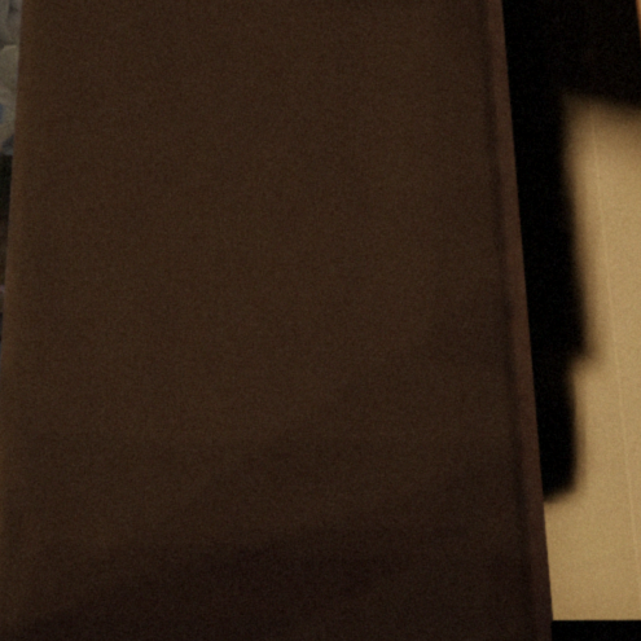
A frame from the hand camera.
Estimate how far the spot at x=99, y=299 lies from the spot at x=320, y=336 in the physical scene. (Unit: centimetres) Answer: 1.9 centimeters.
Which of the spot at x=262, y=311 and the spot at x=573, y=328 is the camera farther from? Answer: The spot at x=573, y=328.
How far does the spot at x=320, y=336 lie from the point of view of this shot (centimetres)? Answer: 6.9 centimeters.
Estimate the camera's range to the spot at x=453, y=540. (Unit: centimetres) Answer: 6.8 centimeters.
What's the range from the camera to the spot at x=93, y=75 (centimetres)? Answer: 7.0 centimeters.
is the spot at x=99, y=299 further away than 4 centimeters from cam
True or false? Answer: True.
I'd like to know the distance between the spot at x=453, y=540 and the spot at x=573, y=328. (Unit: centimetres) Answer: 4.9 centimeters.
distance from camera to the spot at x=91, y=417 (centimetres)? Answer: 6.6 centimeters.
